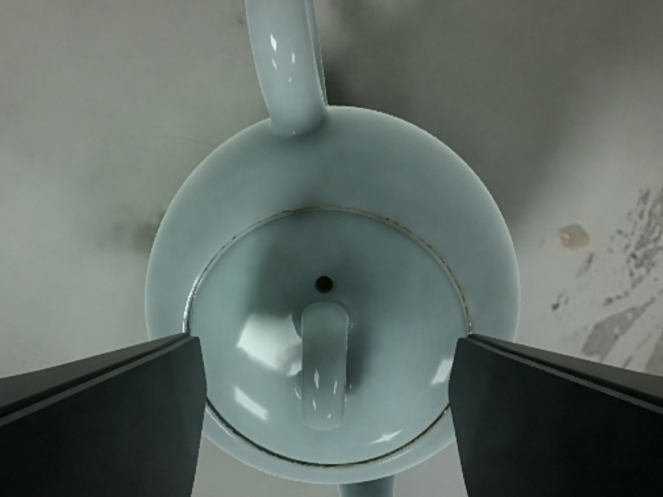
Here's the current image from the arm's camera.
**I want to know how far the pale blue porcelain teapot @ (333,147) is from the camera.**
10.9 centimetres

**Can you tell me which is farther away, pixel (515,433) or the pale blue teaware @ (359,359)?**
the pale blue teaware @ (359,359)

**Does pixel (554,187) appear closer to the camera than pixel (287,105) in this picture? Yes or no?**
no

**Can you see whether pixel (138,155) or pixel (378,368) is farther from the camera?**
pixel (138,155)

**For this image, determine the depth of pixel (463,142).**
18.0 centimetres

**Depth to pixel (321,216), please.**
10.6 centimetres

